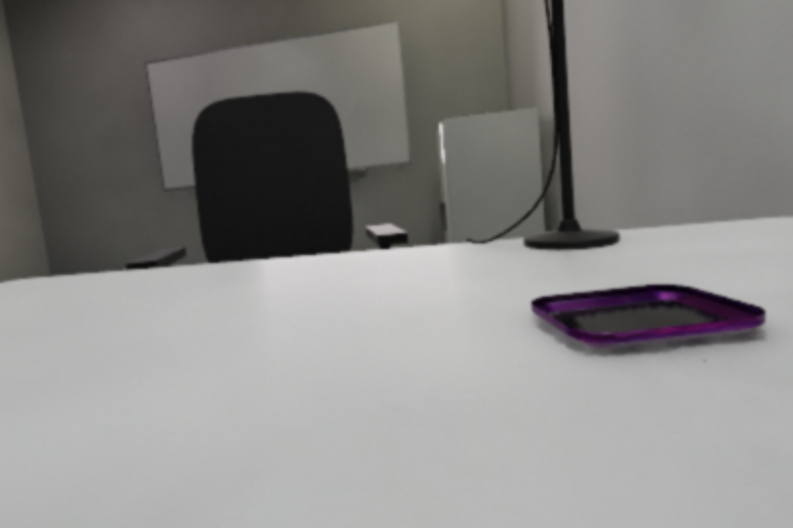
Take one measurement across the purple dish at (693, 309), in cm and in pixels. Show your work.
Actual size ≈ 11.5 cm
Edge pixels: (552, 324), (747, 303)
Apparent size = √((747 − 552)² + (324 − 303)²) = 196 px
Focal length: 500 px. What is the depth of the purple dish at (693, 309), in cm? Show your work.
Depth = focal length × actual size ÷ apparent size = 500 × 11.5 ÷ 196 = 29.3 cm
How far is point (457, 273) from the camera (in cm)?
51.6
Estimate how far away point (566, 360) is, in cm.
26.4
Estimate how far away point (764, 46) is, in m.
0.775
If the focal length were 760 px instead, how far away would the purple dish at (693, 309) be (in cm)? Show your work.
Depth = focal length × actual size ÷ apparent size = 760 × 11.5 ÷ 196 = 44.6 cm
